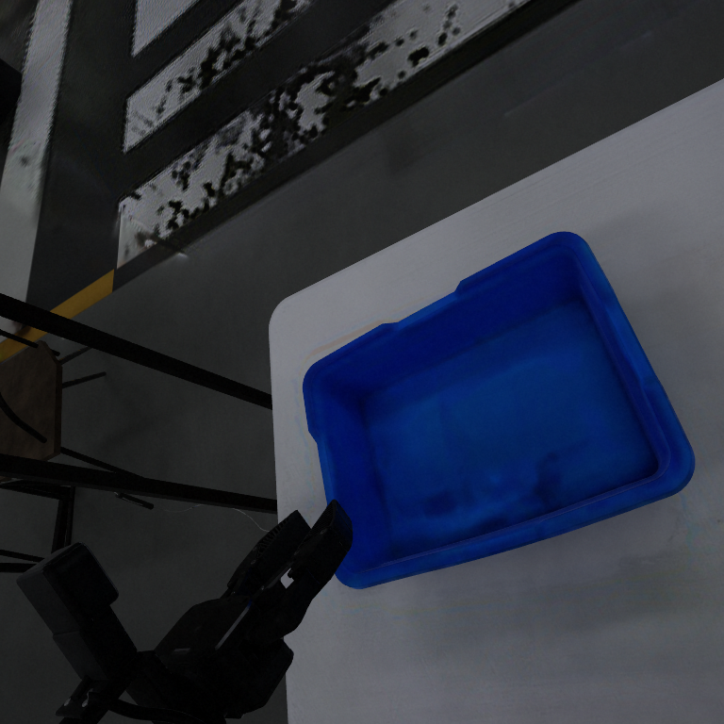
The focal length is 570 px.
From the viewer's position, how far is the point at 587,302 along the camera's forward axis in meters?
0.53

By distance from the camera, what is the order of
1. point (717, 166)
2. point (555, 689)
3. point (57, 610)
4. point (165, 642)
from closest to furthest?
point (57, 610) < point (165, 642) < point (555, 689) < point (717, 166)

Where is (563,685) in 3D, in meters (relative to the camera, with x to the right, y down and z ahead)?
(0.165, 0.265, 0.466)

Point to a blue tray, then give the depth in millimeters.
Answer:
(419, 419), 615 millimeters

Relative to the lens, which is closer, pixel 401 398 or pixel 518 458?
pixel 518 458

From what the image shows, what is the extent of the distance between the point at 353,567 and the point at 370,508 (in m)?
0.07

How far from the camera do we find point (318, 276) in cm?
186.3

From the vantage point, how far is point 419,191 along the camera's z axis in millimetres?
1729

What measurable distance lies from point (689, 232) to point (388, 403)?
13.32 inches

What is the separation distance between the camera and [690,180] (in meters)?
0.53

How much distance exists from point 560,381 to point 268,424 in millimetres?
1349

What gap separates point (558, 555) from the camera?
49.8 centimetres

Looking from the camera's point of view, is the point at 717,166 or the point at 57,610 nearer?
the point at 57,610

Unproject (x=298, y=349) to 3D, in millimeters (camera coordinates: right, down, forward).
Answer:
(-84, -17, 755)

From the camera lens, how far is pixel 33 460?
102.6 centimetres

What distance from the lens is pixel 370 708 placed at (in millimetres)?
552

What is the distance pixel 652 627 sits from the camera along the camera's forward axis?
1.457 ft

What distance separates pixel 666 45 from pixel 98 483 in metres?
1.66
